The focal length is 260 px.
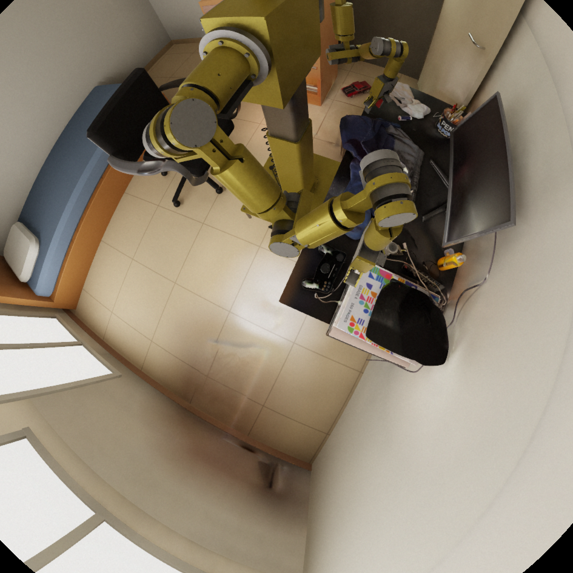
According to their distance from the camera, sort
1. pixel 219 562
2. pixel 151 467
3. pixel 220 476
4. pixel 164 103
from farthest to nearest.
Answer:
pixel 164 103
pixel 220 476
pixel 151 467
pixel 219 562

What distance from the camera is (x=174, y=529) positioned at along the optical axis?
1.995 feet

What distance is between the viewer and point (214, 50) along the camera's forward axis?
366 mm

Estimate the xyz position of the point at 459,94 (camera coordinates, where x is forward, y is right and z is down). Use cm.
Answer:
(100.5, 101.2, -108.7)

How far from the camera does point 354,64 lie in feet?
5.85

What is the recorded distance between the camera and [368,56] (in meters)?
0.63

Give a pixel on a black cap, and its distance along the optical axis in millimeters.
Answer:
[415,324], 678 millimeters

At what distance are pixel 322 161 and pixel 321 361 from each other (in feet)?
3.90

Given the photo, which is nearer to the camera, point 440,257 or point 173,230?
point 440,257

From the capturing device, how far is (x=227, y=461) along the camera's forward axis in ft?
3.94

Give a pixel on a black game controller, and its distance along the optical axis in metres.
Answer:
[330,270], 0.820 metres

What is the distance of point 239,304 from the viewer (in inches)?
65.16

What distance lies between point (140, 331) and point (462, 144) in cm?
215.1

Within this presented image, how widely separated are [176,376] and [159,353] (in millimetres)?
202

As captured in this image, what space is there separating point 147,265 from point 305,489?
182.3cm

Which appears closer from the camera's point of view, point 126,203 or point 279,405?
point 279,405

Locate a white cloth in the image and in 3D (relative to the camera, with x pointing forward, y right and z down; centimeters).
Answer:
(404, 96), at (89.4, 54.5, -85.3)

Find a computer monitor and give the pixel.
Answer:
(476, 208)

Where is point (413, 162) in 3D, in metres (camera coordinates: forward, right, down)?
(0.846, 0.487, -0.463)

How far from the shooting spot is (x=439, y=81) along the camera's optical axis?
123.8cm

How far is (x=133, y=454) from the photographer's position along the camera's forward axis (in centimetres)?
88.8
